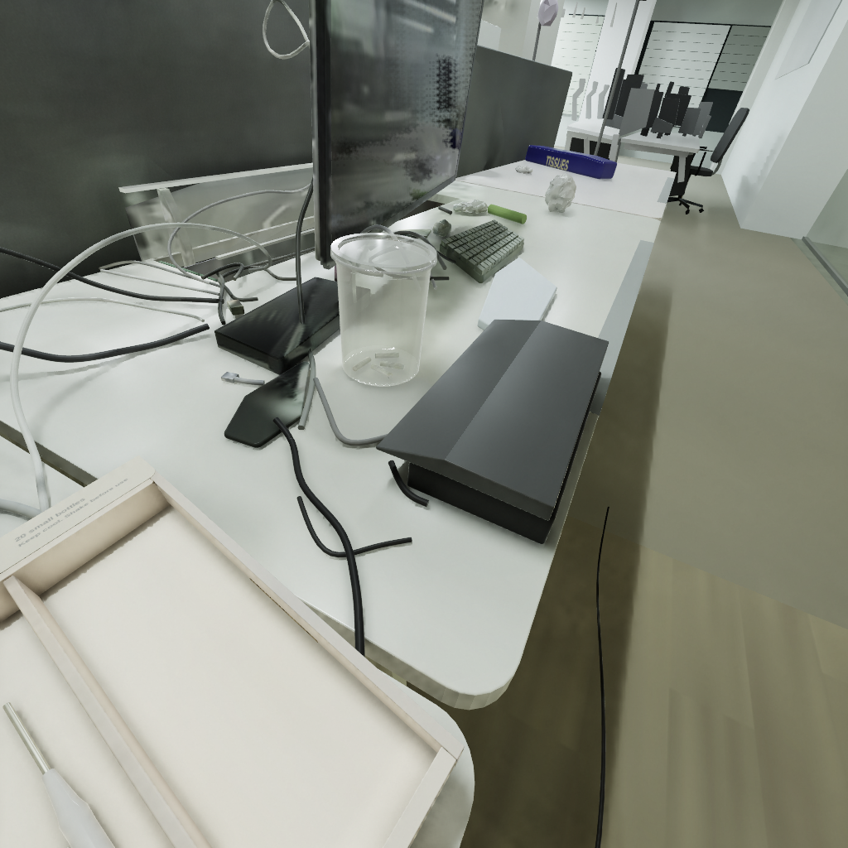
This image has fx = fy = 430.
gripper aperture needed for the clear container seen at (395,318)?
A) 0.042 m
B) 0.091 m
B)
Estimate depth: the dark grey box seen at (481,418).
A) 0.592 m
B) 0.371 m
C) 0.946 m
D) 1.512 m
B)
